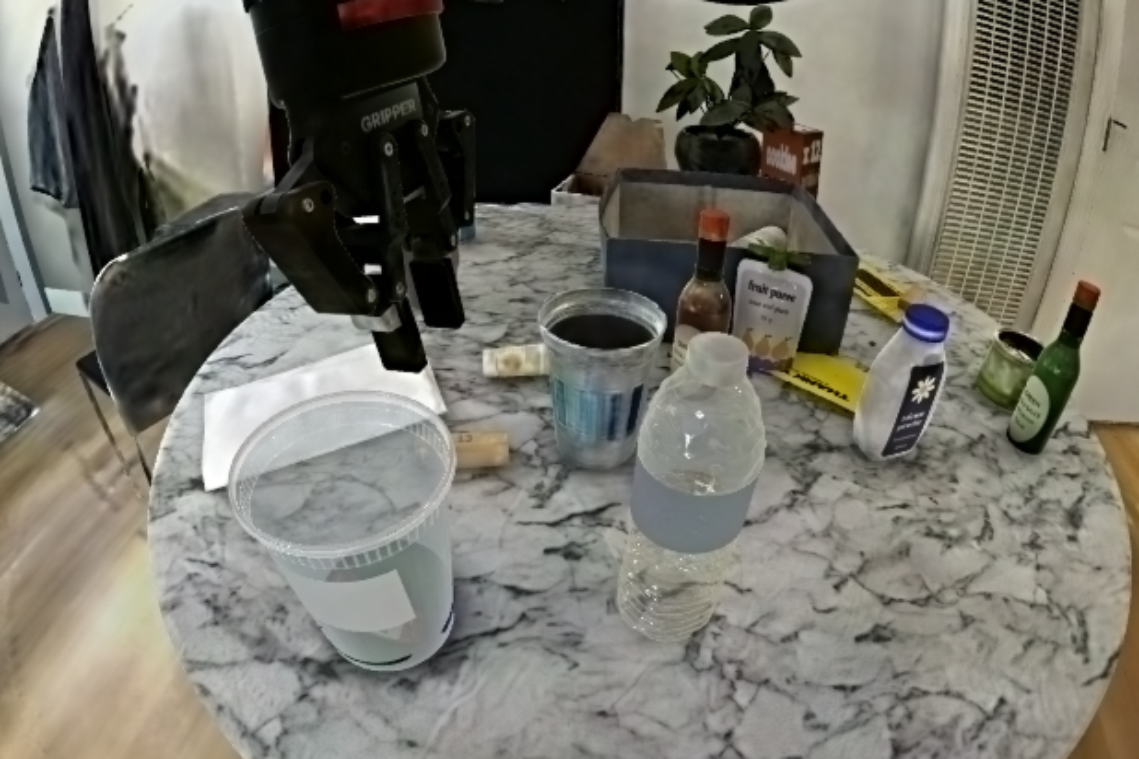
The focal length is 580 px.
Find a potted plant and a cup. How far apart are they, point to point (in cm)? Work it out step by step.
Potted plant: pixel (739, 157), depth ≈ 105.9 cm
Cup: pixel (612, 352), depth ≈ 38.3 cm
Gap in the image plane ≈ 49.3 cm
Depth gap = 105.9 - 38.3 = 67.6 cm
Straight-line distance = √(gap in the image plane² + depth gap²) = √(49.3² + 67.6²) = 83.7 cm
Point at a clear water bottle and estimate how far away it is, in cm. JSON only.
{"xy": [681, 439], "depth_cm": 24.5}
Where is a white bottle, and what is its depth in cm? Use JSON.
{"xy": [891, 413], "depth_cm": 41.4}
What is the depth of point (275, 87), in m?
0.190
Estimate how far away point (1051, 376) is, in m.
0.393
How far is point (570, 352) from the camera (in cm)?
39.5
